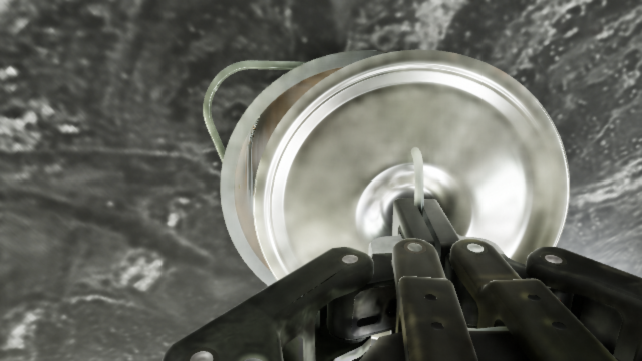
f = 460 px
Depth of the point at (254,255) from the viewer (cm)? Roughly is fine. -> 21 cm
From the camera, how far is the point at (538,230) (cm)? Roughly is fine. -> 18 cm
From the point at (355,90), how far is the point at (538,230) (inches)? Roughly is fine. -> 4 in
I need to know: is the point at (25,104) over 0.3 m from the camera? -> No
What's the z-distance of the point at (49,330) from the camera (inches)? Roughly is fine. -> 11 in
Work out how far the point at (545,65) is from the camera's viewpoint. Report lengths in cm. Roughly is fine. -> 23 cm
